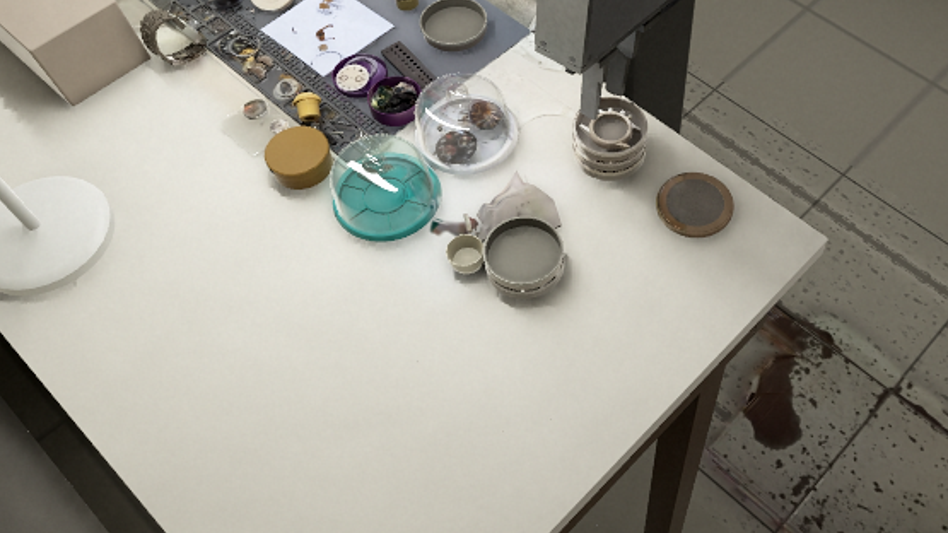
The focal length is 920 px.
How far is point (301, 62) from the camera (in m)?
0.931
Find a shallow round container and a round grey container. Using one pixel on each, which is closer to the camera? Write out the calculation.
Shallow round container: pixel (456, 14), depth: about 97.0 cm
Round grey container: pixel (533, 251), depth: about 79.9 cm
Depths: 79.9 < 97.0
Closer to the camera: round grey container
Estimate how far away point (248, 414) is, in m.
0.734
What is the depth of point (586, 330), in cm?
77.6
